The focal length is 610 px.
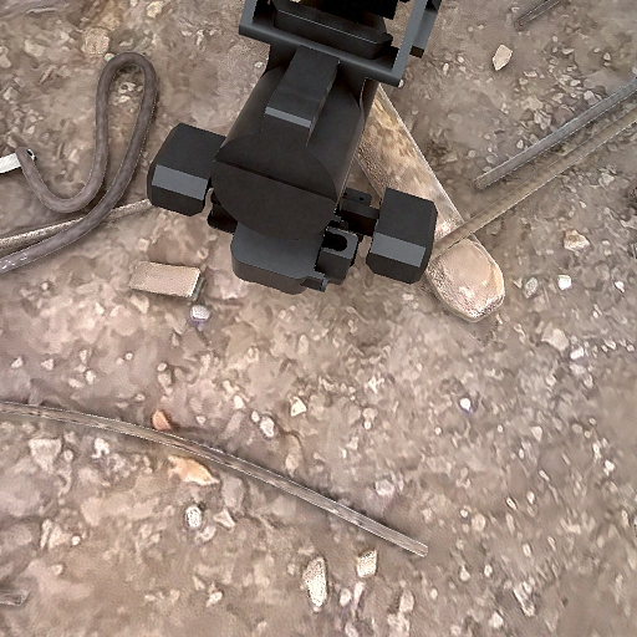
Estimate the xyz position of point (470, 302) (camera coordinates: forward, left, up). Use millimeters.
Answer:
(471, -117, 12)

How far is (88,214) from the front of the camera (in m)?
0.488

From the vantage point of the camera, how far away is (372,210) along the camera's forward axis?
404 mm

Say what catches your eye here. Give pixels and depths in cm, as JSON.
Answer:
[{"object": "long thin brown strip", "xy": [90, 418], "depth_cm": 47.4}, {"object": "long grey bar", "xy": [570, 130], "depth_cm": 53.1}, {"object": "flat beige rectangular block", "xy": [176, 281], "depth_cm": 49.5}, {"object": "looped grey rod", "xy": [149, 74], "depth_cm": 50.9}]

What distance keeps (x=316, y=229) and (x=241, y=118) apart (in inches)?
2.27

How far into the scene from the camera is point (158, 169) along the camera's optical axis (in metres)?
0.381

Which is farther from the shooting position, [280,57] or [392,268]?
[392,268]

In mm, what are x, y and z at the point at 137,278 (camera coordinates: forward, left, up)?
(494, 146, 33)

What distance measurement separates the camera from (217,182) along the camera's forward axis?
27.2cm

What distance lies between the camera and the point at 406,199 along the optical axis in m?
0.407

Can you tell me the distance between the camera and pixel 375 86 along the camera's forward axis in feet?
1.049

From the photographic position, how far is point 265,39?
0.273 m

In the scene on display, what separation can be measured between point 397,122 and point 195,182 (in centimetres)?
18.3

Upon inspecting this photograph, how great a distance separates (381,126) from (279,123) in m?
0.252

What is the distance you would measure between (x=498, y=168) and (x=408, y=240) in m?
0.183

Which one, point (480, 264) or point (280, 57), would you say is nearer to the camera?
point (280, 57)

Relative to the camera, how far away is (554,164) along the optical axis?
0.483 m

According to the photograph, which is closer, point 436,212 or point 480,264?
point 436,212
